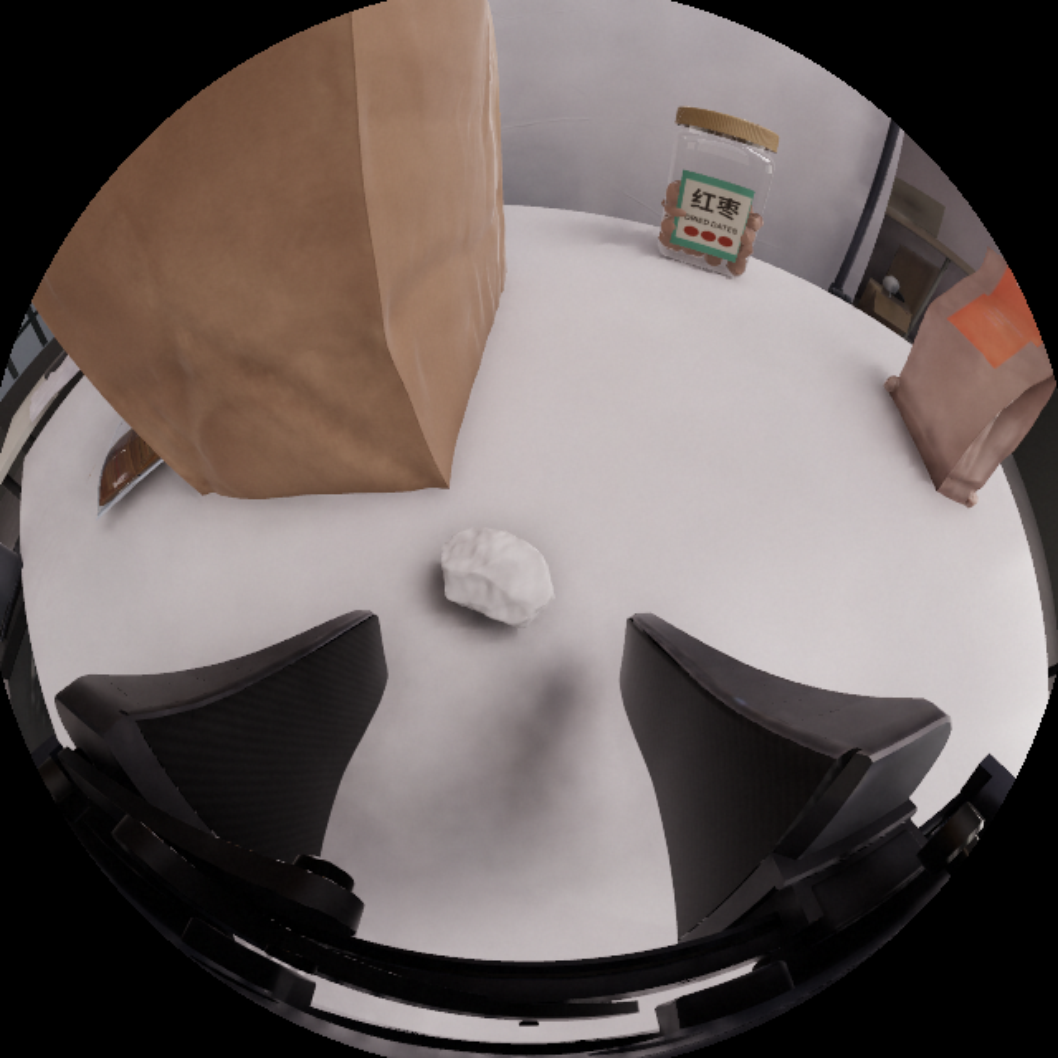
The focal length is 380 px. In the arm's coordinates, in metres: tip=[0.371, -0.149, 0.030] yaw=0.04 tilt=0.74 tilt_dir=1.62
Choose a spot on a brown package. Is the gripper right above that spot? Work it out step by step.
Brown package: at (921, 386)
Going straight down, the gripper lands at: (508, 660)
Offset right in the image: about 0.296 m
Offset up in the image: about 0.147 m
Image right, in the arm's axes = (cos(yaw), sin(yaw)) = (cos(0.04), sin(0.04)) = (0.999, 0.040)
Image up, in the arm's axes = (-sin(yaw), cos(yaw)) = (-0.040, 0.999)
Move = offset right * image right + offset up * image up = 0.296 * (0.999, 0.040) + 0.147 * (-0.040, 0.999) = (0.290, 0.159) m
Target = tip + move = (0.371, -0.149) + (0.290, 0.159) = (0.661, 0.010) m
Distance to move = sqrt(0.290^2 + 0.159^2) = 0.331 m
Lined up (within 0.02 m)? 0.331 >= 0.02, so no
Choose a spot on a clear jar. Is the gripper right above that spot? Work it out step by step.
Clear jar: at (700, 177)
Going straight down, the gripper lands at: (508, 660)
Offset right in the image: about 0.150 m
Offset up in the image: about 0.328 m
Image right, in the arm's axes = (cos(yaw), sin(yaw)) = (cos(0.04), sin(0.04)) = (0.999, 0.040)
Image up, in the arm's axes = (-sin(yaw), cos(yaw)) = (-0.040, 0.999)
Move = offset right * image right + offset up * image up = 0.150 * (0.999, 0.040) + 0.328 * (-0.040, 0.999) = (0.137, 0.334) m
Target = tip + move = (0.371, -0.149) + (0.137, 0.334) = (0.508, 0.185) m
Distance to move = sqrt(0.137^2 + 0.334^2) = 0.361 m
Lined up (within 0.02 m)? 0.361 >= 0.02, so no
